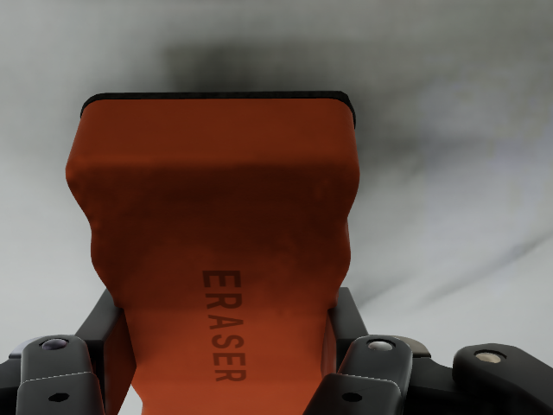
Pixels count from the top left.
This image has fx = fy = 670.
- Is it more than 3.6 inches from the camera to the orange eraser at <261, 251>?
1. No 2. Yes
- 2
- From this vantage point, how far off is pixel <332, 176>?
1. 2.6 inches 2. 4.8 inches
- 2
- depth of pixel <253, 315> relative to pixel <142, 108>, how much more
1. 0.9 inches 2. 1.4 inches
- 1
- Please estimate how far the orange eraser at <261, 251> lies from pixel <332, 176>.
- 1.0 inches.
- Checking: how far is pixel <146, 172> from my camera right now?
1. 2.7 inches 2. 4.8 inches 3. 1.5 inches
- 2
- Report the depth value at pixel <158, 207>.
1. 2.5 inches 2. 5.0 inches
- 2
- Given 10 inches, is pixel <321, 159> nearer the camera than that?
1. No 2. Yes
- 2
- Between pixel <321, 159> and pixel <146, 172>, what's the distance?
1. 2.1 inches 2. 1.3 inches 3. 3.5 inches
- 2
